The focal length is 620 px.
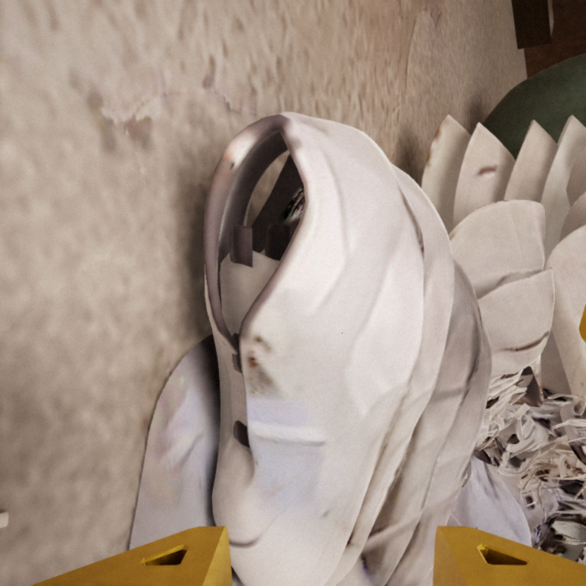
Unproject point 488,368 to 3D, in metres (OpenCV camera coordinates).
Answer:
(0.114, 0.044, 0.363)

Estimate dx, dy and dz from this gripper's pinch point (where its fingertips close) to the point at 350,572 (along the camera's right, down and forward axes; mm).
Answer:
(26, 118, 254)

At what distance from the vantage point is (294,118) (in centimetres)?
26.1

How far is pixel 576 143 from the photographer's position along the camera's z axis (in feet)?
1.751

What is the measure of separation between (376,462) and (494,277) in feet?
0.810

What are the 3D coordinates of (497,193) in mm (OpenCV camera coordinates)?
(184, -90, 560)

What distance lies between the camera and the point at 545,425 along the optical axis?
0.660m

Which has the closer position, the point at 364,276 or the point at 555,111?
the point at 364,276

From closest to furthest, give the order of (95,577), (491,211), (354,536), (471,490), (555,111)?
(95,577) → (354,536) → (491,211) → (471,490) → (555,111)

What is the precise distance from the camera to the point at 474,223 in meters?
0.503

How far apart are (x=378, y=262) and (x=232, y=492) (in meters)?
0.131

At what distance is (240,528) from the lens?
29.6 centimetres

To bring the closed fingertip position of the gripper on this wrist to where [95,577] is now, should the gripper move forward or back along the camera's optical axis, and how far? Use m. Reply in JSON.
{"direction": "back", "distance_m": 0.019}

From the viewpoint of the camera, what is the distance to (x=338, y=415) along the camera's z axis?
284 mm

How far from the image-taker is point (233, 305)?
297 mm

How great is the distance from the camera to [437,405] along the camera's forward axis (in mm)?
334

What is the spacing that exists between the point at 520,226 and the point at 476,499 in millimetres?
388

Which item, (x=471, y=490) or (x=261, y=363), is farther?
(x=471, y=490)

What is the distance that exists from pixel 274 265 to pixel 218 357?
0.074 meters

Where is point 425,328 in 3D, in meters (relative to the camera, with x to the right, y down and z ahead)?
(0.061, 0.016, 0.289)

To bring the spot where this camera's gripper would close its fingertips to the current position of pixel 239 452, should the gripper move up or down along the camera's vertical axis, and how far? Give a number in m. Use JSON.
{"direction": "down", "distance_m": 0.040}

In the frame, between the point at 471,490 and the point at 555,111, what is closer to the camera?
the point at 471,490

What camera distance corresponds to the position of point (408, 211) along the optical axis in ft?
0.911

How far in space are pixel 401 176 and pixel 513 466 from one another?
1.673ft

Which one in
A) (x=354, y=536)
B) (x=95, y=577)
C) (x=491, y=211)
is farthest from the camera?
(x=491, y=211)

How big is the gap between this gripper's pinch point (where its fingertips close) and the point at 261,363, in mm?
174

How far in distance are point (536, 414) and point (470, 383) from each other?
367 millimetres
